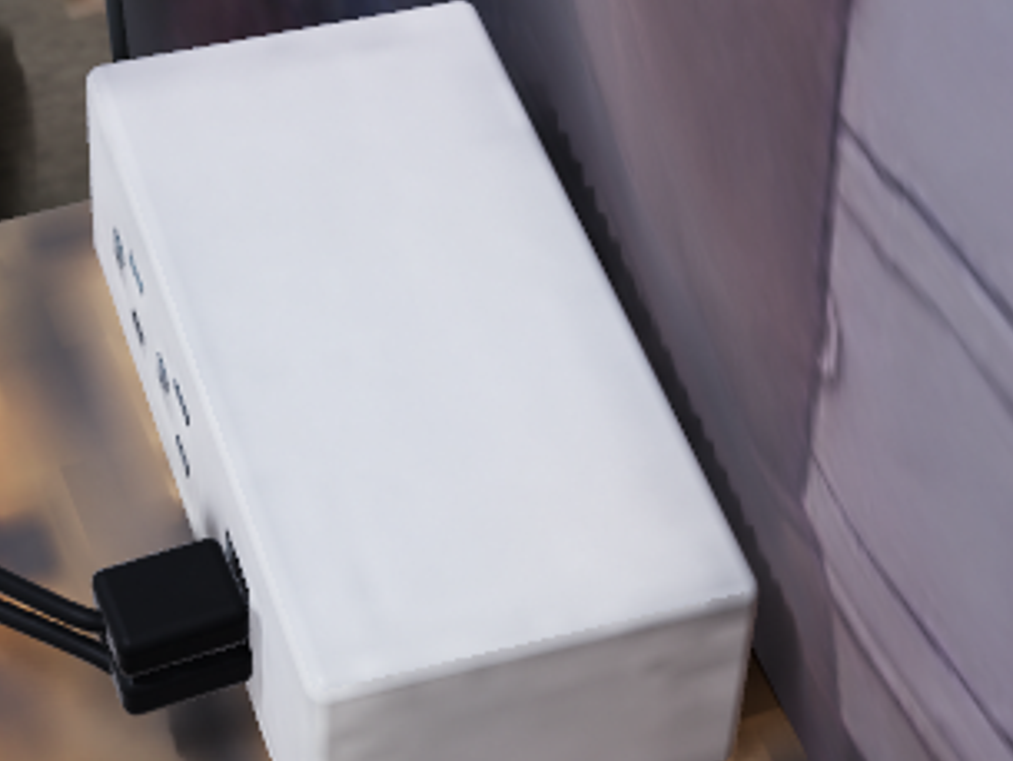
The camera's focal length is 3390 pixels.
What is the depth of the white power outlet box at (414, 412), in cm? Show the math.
Real size ≈ 7.9 cm
Edge pixels: (179, 494), (637, 336)
Size in the image = √((637 - 179)² + (494 - 336)²) = 484 px
Depth = focal length · real size / size in the image = 3390 · 7.9 / 484 = 55.3 cm
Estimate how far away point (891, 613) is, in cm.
46.4
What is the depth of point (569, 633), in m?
0.497
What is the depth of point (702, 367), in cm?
53.9
